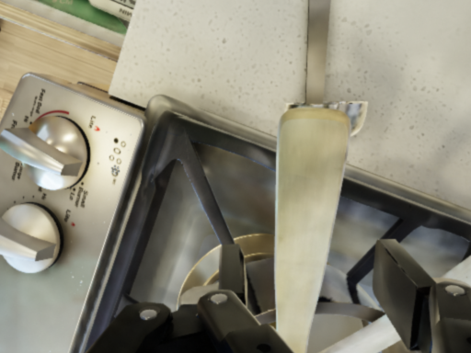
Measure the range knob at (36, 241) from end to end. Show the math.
Physical span ≈ 5.3 cm
Edge pixels: (0, 217), (59, 257)
Span in pixels = √((59 - 0)² + (257 - 217)²) = 71 px
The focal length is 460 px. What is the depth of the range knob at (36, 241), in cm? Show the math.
Distance = focal length · physical span / span in pixels = 460 · 5.3 / 71 = 34.3 cm
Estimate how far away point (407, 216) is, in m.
0.338
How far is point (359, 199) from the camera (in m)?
0.332
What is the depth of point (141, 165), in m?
0.344
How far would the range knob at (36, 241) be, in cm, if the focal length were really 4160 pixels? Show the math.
Distance = focal length · physical span / span in pixels = 4160 · 5.3 / 71 = 310.5 cm
